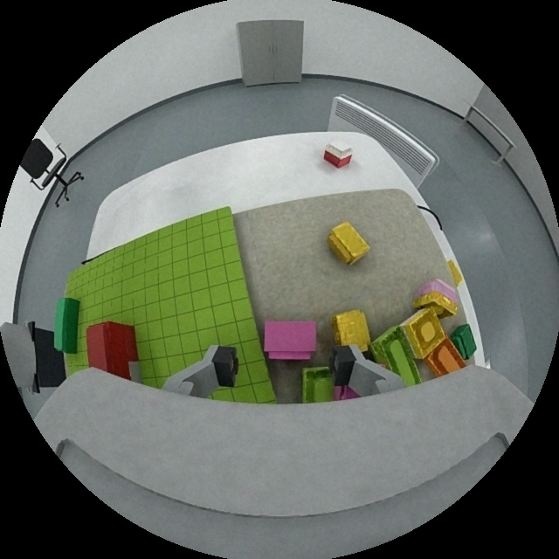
Which is further into the scene, the pink toy brick @ x=280, y=334 or the yellow toy brick @ x=345, y=233?

yellow toy brick

what's the real distance the pink toy brick @ x=280, y=334 to the green toy brick @ x=66, y=317
(in cm) A rough figure will do.

24

How far does the green toy brick @ x=66, y=317 lie from the point of view of this shot in cm? A rough figure will do.

12

How far from the camera would you say the spot at x=424, y=330 is in cm? A rough figure will do.

12

So is the spot at x=422, y=369 further from the camera than 6 centimetres, would you say? Yes or no?

yes

camera to the spot at x=148, y=320 longer than camera to the spot at x=431, y=200? Yes or no?

no

Camera-to-spot at x=250, y=283 range in cm? A rough figure will do.

16

Measure how far the yellow toy brick @ x=345, y=233 and the spot at x=250, y=283 are from each other. (in cm) A rough figure will do.

9

